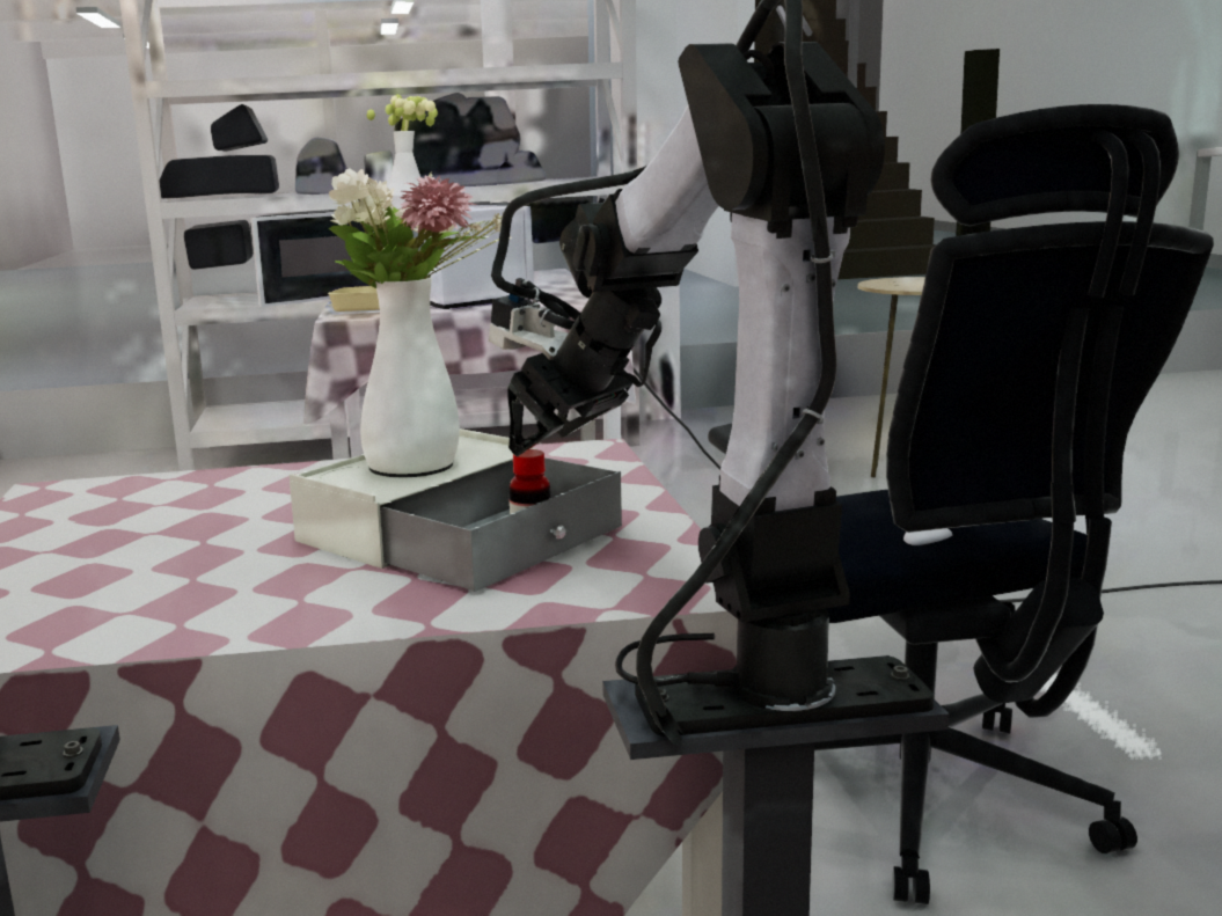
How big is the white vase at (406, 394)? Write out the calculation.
Physical span ≈ 20.5 cm
Endpoints: (395, 281), (414, 476)
Span in the image = √((414 - 395)² + (476 - 281)²) = 196 px
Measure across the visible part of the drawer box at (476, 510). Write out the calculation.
Physical span ≈ 31.3 cm
Endpoints: (311, 469), (590, 539)
Span in the image = √((590 - 311)² + (539 - 469)²) = 288 px
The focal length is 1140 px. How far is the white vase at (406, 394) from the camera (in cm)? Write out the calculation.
Distance = focal length · physical span / span in the image = 1140 · 20.5 / 196 = 119.2 cm
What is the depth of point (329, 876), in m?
1.024
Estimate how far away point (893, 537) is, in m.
1.965
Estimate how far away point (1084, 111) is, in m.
1.541
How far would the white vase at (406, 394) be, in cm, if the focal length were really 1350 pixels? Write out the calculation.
Distance = focal length · physical span / span in the image = 1350 · 20.5 / 196 = 141.2 cm
